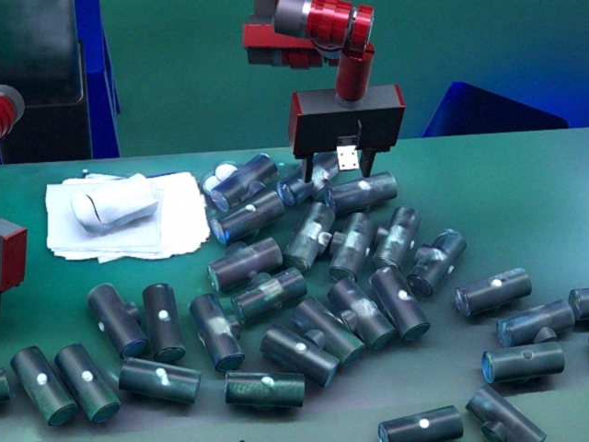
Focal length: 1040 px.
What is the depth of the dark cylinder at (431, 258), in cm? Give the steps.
Real size: about 6.1 cm
Edge pixels: (418, 248), (449, 273)
Size in pixels = sqrt((449 - 418)^2 + (273 - 248)^2) = 40 px
Distance from the camera = focal length * real size / size in pixels = 1040 * 6.1 / 40 = 158.6 cm
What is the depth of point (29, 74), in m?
1.74
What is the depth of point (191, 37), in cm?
299.1
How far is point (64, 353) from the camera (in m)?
1.47
